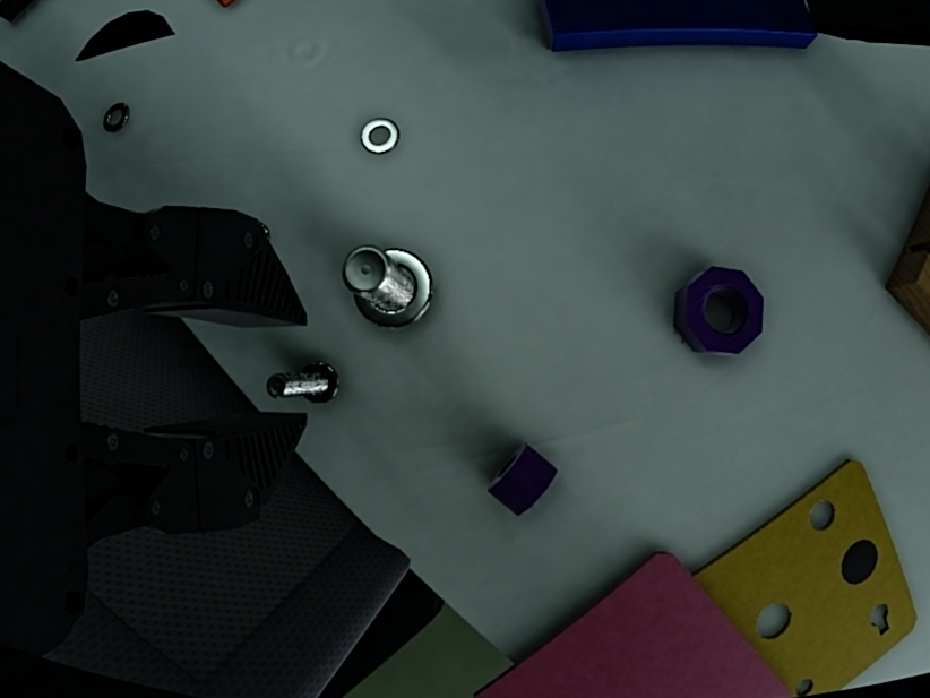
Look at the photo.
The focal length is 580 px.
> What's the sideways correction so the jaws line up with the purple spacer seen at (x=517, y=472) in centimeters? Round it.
9 cm right
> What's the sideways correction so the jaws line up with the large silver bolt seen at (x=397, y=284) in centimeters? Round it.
4 cm right
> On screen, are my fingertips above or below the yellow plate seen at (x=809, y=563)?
above
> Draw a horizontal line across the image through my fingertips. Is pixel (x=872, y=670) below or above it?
below
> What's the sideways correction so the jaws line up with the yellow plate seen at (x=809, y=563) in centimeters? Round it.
25 cm right
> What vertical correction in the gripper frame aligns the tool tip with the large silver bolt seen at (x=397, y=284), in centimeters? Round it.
3 cm up
